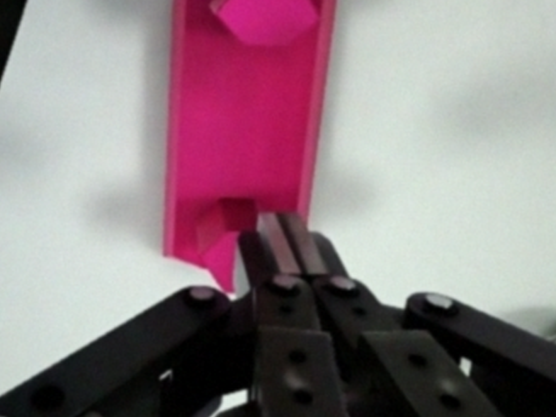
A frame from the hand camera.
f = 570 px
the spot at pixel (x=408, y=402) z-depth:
4in.
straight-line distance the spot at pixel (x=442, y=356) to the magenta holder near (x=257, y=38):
5in.
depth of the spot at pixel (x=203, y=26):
8in.
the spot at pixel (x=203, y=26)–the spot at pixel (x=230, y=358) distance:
5in.
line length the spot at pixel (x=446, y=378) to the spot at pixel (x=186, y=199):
6in.
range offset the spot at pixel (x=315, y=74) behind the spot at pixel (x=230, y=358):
4in.
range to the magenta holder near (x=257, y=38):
7in.
